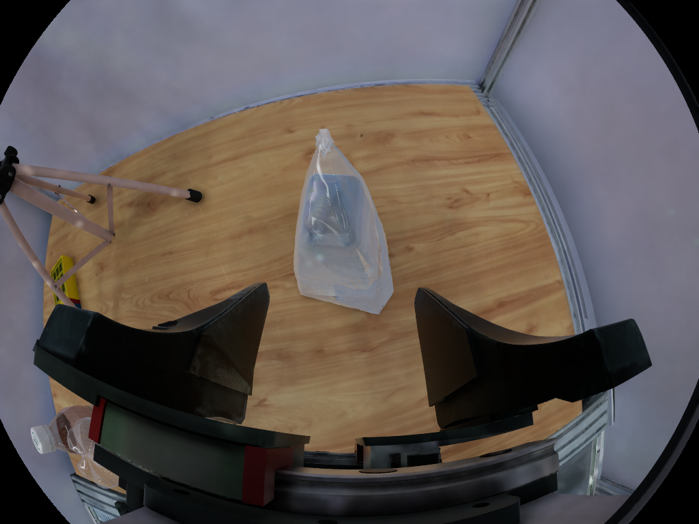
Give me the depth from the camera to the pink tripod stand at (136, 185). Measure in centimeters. 26.8 centimeters
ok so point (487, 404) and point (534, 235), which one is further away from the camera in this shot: point (534, 235)
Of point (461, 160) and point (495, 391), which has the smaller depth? point (495, 391)
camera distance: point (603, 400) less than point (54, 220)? yes
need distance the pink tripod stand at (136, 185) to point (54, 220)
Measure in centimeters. 49.7 centimeters
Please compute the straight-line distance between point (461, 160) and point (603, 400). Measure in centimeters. 56.1 centimeters
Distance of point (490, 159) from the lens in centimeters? 40.1 centimeters
